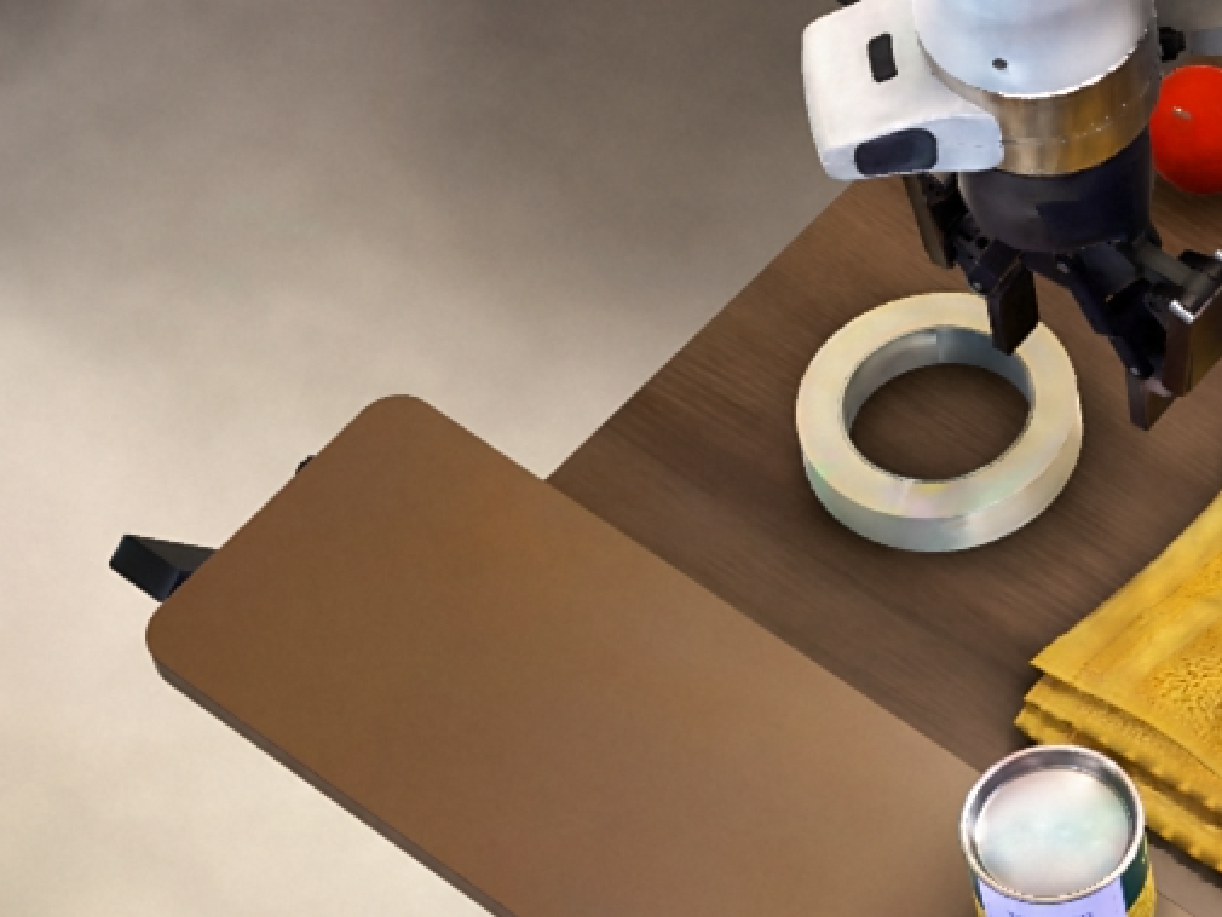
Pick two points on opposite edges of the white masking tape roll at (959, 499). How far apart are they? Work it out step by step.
Actual size: about 11.2 cm
Opposite edges: (800, 442), (1078, 402)
Size in the image = sqrt((1078 - 800)^2 + (442 - 402)^2) = 281 px
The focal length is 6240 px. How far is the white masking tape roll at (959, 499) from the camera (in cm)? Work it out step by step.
Depth = focal length * actual size / size in the image = 6240 * 11.2 / 281 = 248.7 cm
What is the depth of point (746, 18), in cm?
359.8
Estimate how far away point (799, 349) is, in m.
2.559
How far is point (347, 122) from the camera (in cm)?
358.9
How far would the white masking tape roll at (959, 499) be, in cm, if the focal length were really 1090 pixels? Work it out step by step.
Depth = focal length * actual size / size in the image = 1090 * 11.2 / 281 = 43.4 cm
